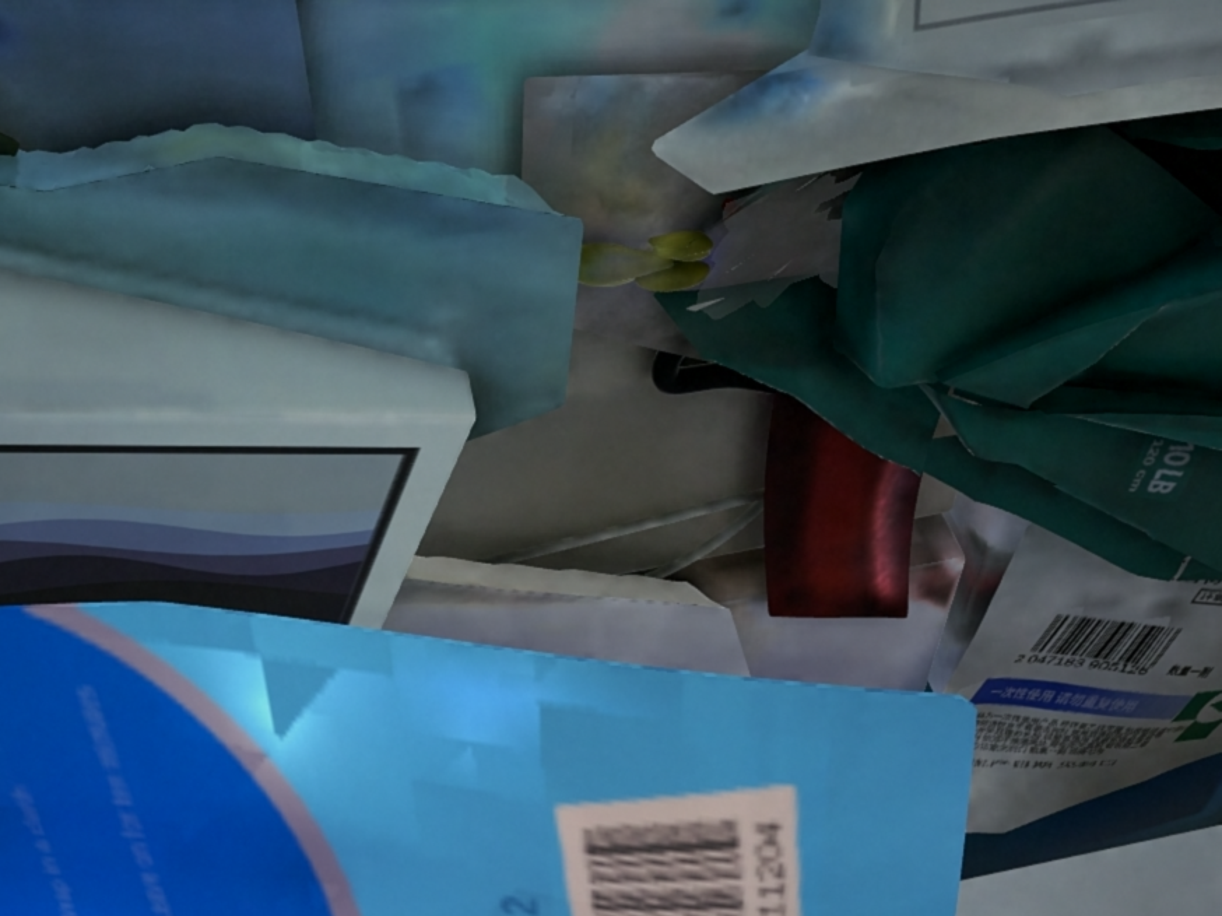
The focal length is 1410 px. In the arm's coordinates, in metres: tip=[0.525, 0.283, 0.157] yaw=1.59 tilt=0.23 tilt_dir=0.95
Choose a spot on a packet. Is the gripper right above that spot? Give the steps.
Packet: pixel (801, 132)
Spot straight below the gripper: (259, 35)
Error right in the image ≈ 0.079 m
Error up in the image ≈ -0.007 m
Image right, in the arm's axes = (cos(yaw), sin(yaw)) = (cos(1.59), sin(1.59)) = (-0.019, 1.000)
Image up, in the arm's axes = (-sin(yaw), cos(yaw)) = (-1.000, -0.019)
Move = error right × image right + error up × image up = 0.079 × (-0.019, 1.000) + (-0.007) × (-1.000, -0.019) = (0.005, 0.079) m
Goal = tip + move = (0.525, 0.283) + (0.005, 0.079) = (0.530, 0.362) m
Length of the move = √(0.005² + 0.079²) = 0.079 m
Lined up (within 0.02 m)? 0.079 ≥ 0.02, so no
